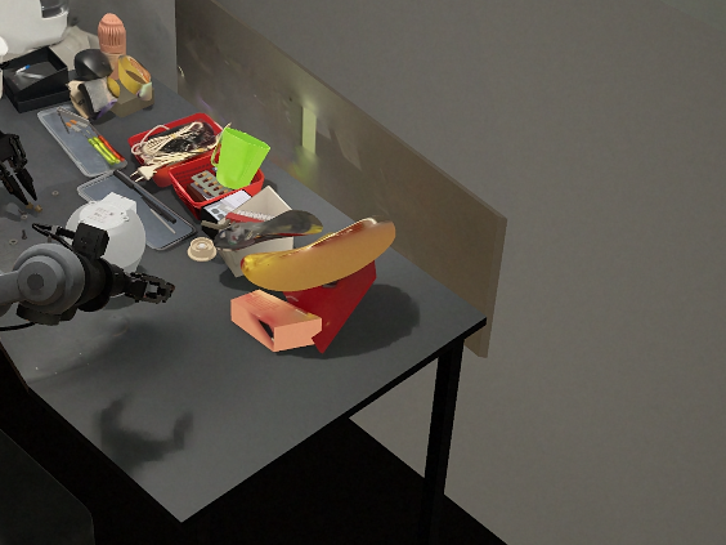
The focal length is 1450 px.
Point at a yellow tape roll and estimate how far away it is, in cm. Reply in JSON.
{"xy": [143, 89], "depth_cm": 291.6}
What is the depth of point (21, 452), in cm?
287.1
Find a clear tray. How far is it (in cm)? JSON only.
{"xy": [93, 164], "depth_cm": 279.8}
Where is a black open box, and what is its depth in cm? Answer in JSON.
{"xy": [44, 70], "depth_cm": 299.8}
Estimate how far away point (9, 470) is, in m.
2.83
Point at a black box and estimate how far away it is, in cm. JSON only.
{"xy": [49, 98], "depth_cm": 293.5}
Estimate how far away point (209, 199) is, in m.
2.71
